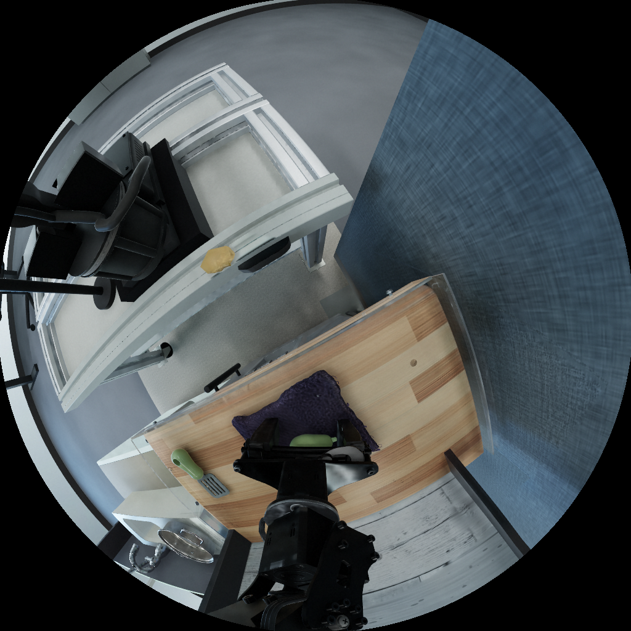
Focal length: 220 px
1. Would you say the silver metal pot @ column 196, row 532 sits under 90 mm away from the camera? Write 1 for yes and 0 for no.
0
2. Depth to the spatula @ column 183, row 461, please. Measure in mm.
178 mm
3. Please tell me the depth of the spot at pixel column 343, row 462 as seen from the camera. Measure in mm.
123 mm
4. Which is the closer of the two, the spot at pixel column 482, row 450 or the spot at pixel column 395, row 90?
the spot at pixel column 482, row 450
